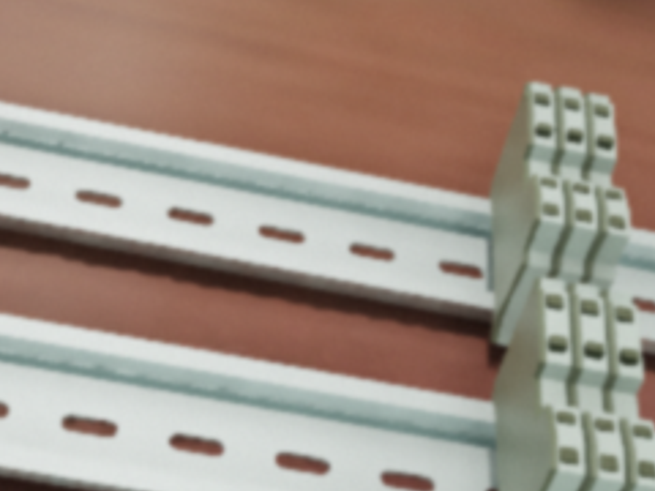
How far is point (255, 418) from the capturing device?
0.284 metres

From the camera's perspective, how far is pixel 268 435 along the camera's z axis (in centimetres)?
28.1

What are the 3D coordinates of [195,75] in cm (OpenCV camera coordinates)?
(-3.2, -4.1, 36.1)

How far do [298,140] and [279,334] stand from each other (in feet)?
0.208

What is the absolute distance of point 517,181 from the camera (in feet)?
1.010

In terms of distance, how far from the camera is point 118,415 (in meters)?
0.278

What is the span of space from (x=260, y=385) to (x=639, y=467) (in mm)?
76

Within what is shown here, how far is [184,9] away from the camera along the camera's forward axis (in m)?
0.381

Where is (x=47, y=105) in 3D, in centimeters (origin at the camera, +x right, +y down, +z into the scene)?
(-6.4, -3.2, 34.2)

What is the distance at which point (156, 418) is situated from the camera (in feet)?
0.915

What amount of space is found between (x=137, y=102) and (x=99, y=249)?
0.051 m

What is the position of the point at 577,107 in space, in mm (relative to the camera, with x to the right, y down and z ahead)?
(52, -29, 311)

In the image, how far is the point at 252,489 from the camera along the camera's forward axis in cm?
26.3

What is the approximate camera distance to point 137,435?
27.5 cm

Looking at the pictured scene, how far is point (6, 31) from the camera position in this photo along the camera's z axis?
36.0cm
